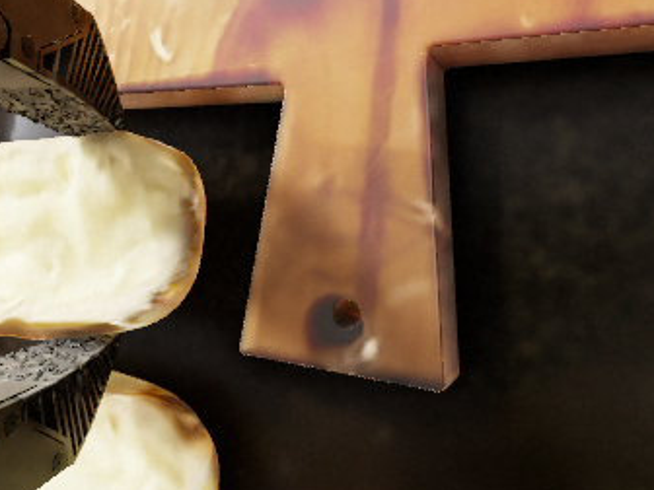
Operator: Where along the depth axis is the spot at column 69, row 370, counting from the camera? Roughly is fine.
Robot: 15 centimeters
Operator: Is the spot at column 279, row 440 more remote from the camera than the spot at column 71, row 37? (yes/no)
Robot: yes
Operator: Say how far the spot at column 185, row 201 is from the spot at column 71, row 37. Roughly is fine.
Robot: 6 centimeters
